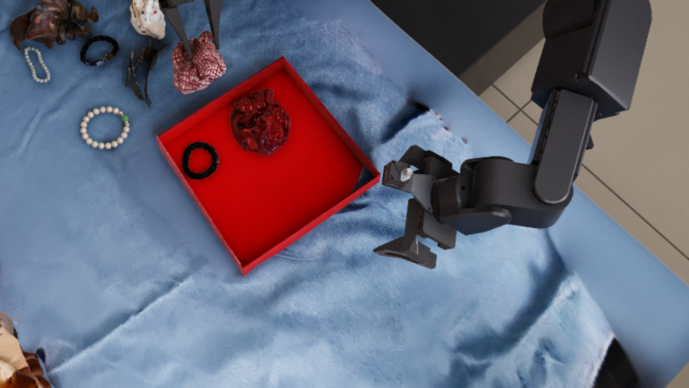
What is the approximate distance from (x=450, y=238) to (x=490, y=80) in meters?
0.842

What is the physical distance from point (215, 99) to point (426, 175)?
0.414 m

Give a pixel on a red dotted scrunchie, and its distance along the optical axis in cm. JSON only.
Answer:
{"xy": [251, 117], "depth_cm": 160.8}

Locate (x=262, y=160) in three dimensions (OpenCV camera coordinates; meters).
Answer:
(-0.121, -0.049, 1.612)

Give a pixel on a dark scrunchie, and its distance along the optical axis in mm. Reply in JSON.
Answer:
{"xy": [50, 18], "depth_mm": 1613}

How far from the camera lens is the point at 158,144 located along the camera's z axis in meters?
1.600

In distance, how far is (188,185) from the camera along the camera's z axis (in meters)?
1.556

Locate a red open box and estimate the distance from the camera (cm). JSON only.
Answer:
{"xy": [266, 192], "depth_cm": 159.2}

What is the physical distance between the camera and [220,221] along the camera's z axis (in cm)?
157.2

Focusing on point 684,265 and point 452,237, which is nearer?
point 452,237

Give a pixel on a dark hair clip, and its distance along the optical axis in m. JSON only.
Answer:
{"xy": [148, 52], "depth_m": 1.644}

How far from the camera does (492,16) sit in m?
1.991

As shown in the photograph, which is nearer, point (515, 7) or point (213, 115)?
point (213, 115)

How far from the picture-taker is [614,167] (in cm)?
217.0

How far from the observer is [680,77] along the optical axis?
7.406 ft

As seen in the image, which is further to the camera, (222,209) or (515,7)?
(515,7)

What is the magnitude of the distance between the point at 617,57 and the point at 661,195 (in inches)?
35.22

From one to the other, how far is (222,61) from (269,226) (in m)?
0.245

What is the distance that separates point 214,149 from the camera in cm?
160.7

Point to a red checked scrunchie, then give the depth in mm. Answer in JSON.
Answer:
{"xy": [187, 70], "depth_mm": 1502}

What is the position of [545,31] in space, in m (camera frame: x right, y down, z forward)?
(0.257, -0.207, 1.405)

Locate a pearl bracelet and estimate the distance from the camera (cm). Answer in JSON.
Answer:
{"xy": [117, 111], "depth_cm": 162.9}

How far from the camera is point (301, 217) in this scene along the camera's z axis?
1.579m
